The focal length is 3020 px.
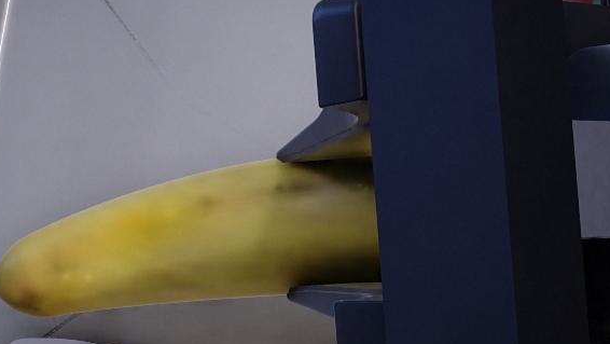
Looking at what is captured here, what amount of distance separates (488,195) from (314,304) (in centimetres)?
16.5

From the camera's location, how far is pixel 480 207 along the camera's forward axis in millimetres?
494

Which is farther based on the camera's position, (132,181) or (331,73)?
(132,181)

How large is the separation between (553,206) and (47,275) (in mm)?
192

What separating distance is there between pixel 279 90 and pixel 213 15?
2.5 centimetres

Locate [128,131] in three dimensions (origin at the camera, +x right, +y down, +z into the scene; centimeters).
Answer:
(-4.3, -1.0, 74.0)

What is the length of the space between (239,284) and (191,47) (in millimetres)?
93

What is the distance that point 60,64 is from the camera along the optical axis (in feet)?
2.44

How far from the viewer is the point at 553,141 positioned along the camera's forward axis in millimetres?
506

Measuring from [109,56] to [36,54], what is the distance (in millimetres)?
18

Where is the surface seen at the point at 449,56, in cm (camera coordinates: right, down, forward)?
(2.4, -1.9, 49.7)

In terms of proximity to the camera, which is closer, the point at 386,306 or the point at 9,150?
the point at 386,306

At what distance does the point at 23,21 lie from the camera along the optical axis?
746 mm

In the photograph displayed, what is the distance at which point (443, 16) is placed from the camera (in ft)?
1.63

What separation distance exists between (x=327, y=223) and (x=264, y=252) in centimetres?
1.5

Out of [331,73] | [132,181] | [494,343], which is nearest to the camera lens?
[494,343]

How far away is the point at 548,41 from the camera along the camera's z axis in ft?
1.67

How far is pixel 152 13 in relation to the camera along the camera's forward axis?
2.449ft

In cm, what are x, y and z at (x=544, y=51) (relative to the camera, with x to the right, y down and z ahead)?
(4.0, -2.0, 50.7)

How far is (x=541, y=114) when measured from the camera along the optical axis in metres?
0.50

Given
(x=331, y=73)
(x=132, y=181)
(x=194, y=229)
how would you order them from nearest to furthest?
1. (x=331, y=73)
2. (x=194, y=229)
3. (x=132, y=181)

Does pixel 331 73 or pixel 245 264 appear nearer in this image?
pixel 331 73

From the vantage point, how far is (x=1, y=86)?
0.74 m
